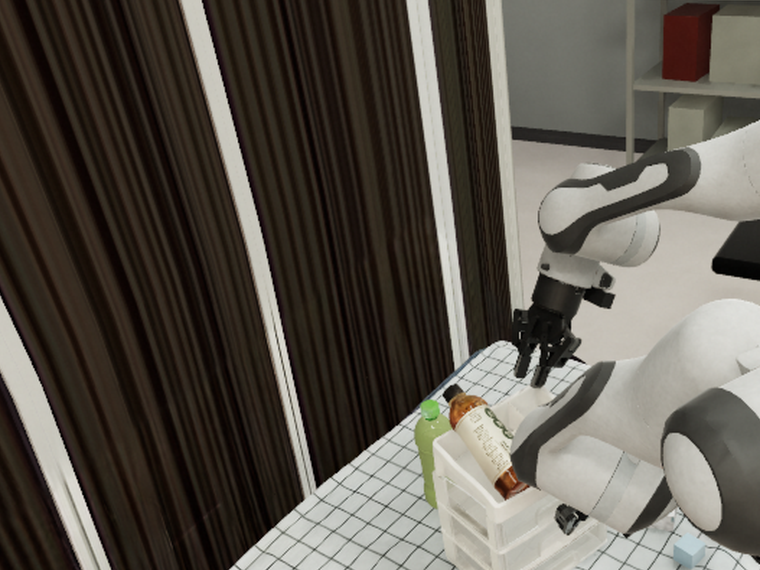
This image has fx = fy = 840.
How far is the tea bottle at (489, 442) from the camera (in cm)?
126.7
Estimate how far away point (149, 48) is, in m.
1.28
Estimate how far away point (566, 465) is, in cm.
90.7
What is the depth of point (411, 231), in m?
1.90
